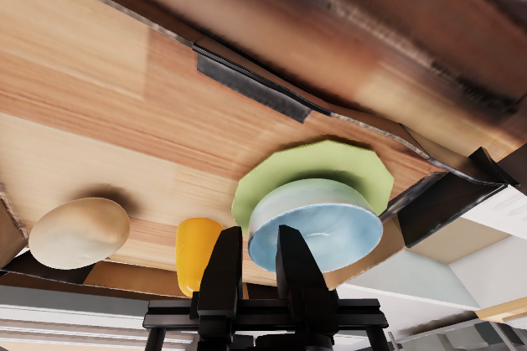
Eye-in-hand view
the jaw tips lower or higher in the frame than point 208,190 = lower
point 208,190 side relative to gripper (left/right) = left
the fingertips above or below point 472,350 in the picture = above
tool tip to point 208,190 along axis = 0.023 m
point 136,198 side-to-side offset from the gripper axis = left 0.078 m
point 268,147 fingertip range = 0.050 m
